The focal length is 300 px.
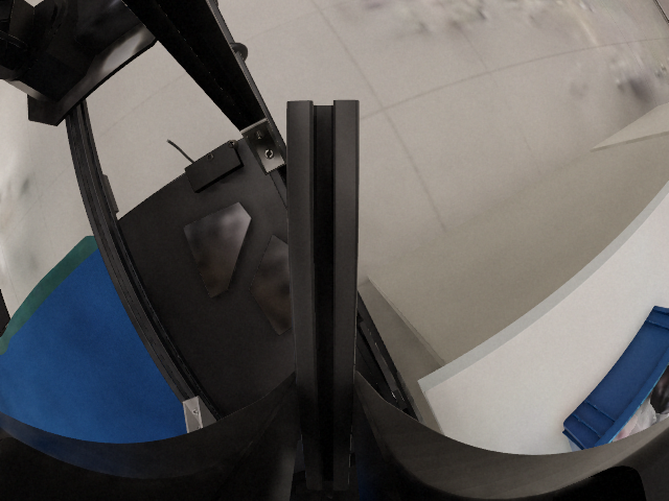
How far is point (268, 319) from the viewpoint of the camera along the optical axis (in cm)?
23.3

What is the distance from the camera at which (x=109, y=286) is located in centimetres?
22.0

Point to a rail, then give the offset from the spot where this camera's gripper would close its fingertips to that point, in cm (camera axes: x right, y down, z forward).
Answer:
(336, 199), offset (0.5, -6.5, -3.4)

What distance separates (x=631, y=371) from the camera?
0.791ft

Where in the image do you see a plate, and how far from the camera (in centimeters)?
[215, 238], 22.6 centimeters

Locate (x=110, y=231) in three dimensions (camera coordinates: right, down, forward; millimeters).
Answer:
(-192, -17, 205)

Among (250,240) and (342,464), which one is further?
(250,240)

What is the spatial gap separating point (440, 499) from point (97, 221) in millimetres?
294

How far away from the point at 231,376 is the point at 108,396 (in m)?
0.17

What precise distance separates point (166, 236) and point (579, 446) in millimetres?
539

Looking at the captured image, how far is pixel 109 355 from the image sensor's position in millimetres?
232

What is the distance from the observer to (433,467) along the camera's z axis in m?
0.03

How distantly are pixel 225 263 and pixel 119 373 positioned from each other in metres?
0.18

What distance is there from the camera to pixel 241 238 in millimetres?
227

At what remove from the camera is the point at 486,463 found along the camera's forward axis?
29 mm

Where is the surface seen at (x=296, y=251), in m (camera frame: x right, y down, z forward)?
(-0.011, 0.000, 0.083)

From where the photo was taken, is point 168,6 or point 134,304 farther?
point 134,304

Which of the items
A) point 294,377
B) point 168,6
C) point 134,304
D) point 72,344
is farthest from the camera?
point 72,344

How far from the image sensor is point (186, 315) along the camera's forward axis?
0.23m
